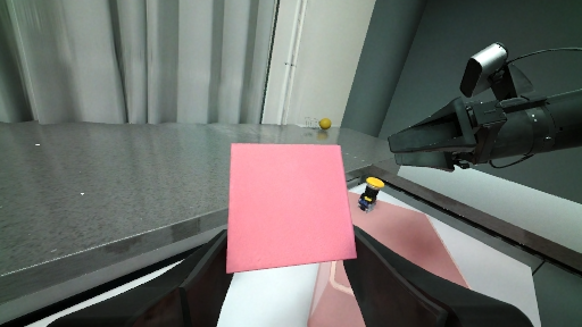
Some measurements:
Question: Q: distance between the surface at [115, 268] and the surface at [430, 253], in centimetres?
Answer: I get 52.7 centimetres.

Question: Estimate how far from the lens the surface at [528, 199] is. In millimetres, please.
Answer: Close to 739 millimetres.

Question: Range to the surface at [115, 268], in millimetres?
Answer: Estimated at 304 millimetres.

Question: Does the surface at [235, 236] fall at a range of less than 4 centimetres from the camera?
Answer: No

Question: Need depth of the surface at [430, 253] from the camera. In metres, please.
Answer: I'd say 0.354 metres.

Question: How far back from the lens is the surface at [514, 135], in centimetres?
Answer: 20.0 centimetres or so.

